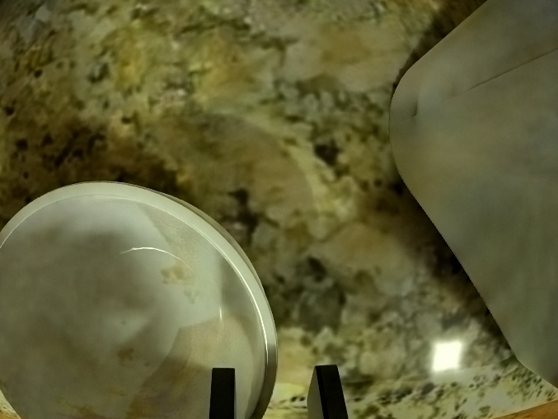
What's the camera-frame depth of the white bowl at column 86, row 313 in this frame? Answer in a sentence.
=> The distance between the lens and the white bowl at column 86, row 313 is 14.6 cm.
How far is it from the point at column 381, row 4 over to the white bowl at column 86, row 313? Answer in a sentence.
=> The real-world distance between the point at column 381, row 4 and the white bowl at column 86, row 313 is approximately 20.5 cm.
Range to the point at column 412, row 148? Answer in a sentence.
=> The depth of the point at column 412, row 148 is 12.5 cm.
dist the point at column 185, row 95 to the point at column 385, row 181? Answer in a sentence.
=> distance from the point at column 185, row 95 to the point at column 385, row 181 is roughly 9.8 cm
